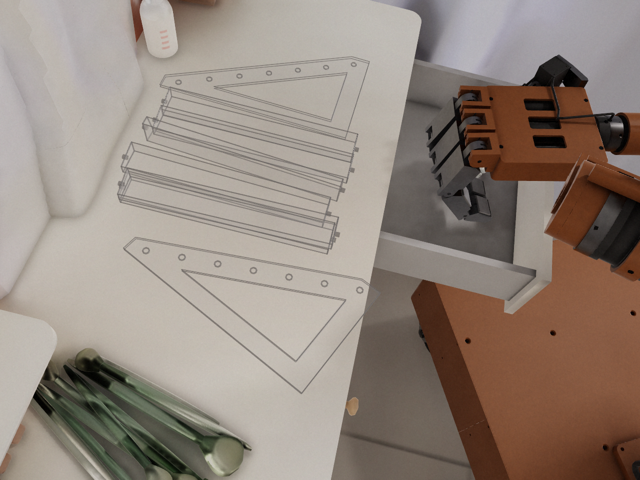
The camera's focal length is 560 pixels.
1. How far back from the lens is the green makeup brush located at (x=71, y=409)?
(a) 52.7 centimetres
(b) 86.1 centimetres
a
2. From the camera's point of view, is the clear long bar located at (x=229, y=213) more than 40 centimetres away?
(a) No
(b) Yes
b
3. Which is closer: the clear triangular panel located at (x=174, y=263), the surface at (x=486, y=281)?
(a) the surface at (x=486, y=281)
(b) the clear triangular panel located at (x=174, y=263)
b
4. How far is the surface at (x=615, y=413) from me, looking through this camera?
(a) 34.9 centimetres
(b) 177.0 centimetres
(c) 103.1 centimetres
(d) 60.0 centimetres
c
